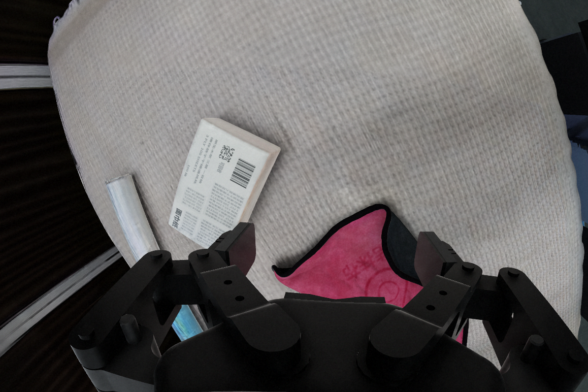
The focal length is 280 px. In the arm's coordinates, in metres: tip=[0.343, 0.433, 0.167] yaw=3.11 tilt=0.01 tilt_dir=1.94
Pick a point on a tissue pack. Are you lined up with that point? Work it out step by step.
Tissue pack: at (208, 175)
Spot straight below the gripper: (337, 173)
Offset right in the image ≈ -0.138 m
Offset up in the image ≈ 0.003 m
Image right, in the arm's axes = (cos(yaw), sin(yaw)) = (cos(3.11), sin(3.11)) = (-1.000, 0.032)
Image up, in the arm's axes = (-sin(yaw), cos(yaw)) = (-0.032, -1.000)
Move = offset right × image right + offset up × image up = -0.138 × (-1.000, 0.032) + 0.003 × (-0.032, -1.000) = (0.138, -0.007) m
Goal = tip + move = (0.343, 0.433) + (0.138, -0.007) = (0.481, 0.426) m
Distance to move = √(0.138² + (-0.007)²) = 0.138 m
Lined up (within 0.02 m)? 0.138 ≥ 0.02, so no
